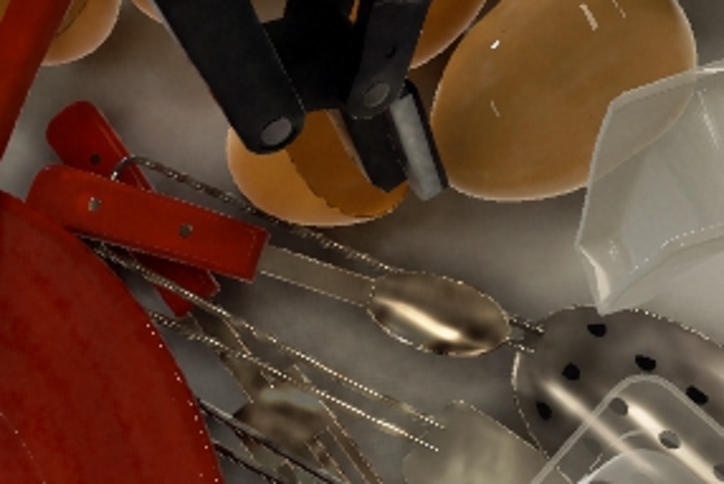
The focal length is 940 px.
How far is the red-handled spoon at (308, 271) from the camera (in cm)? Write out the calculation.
True size ≈ 12.6 cm
Opposite edges: (33, 180), (508, 337)
Apparent size = √((508 - 33)² + (337 - 180)²) = 500 px
Distance = focal length · true size / apparent size = 940 · 12.6 / 500 = 23.7 cm
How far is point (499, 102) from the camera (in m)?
0.195
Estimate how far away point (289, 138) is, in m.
0.160
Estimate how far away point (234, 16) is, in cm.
13.6
